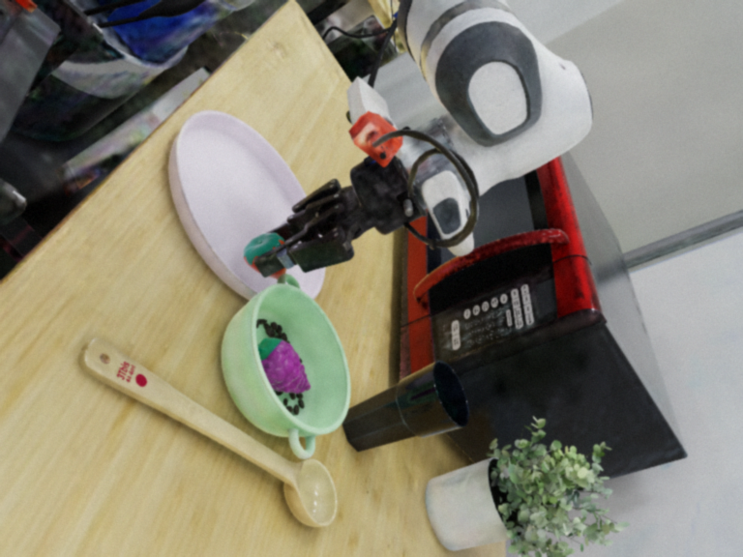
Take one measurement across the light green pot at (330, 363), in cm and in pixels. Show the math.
Actual size: about 15.1 cm
Edges: (238, 311), (338, 426)
Apparent size = sqrt((338 - 238)^2 + (426 - 311)^2) = 152 px
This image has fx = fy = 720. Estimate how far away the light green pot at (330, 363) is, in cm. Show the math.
Depth = focal length * actual size / apparent size = 720 * 15.1 / 152 = 71.5 cm
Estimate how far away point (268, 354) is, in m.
0.692
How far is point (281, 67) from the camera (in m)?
1.091
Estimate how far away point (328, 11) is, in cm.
232.1
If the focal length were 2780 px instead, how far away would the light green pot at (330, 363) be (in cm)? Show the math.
Depth = focal length * actual size / apparent size = 2780 * 15.1 / 152 = 276.2 cm
